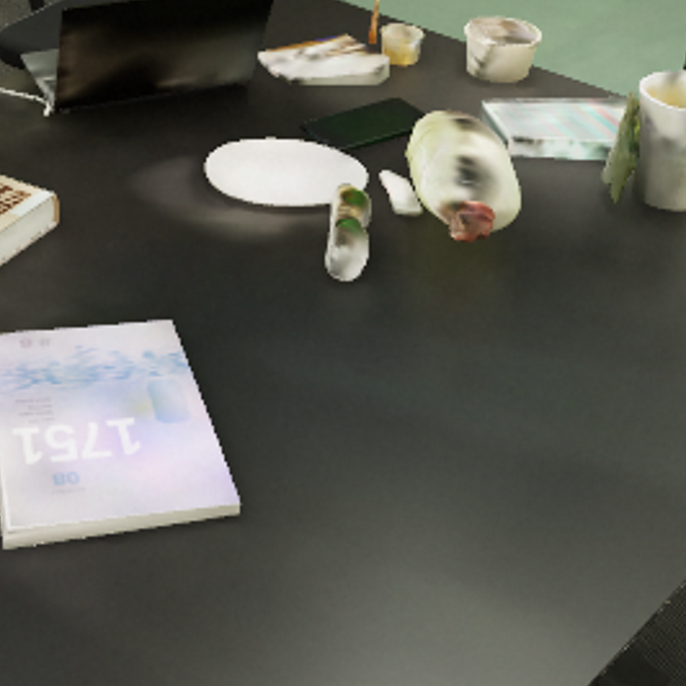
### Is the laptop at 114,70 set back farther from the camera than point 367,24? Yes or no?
no

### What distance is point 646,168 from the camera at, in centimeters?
Looking through the camera, point 646,168 is about 163 centimetres away.

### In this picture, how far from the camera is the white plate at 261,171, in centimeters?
Along the camera's viewing axis, the white plate at 261,171 is 166 centimetres out.

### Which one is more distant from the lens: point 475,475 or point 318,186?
Of the two, point 475,475 and point 318,186, the farther is point 318,186.

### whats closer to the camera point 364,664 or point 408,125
Of point 364,664 and point 408,125, the one in front from the camera's view is point 364,664.

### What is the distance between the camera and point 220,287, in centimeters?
From the lens, point 220,287 is about 144 centimetres away.

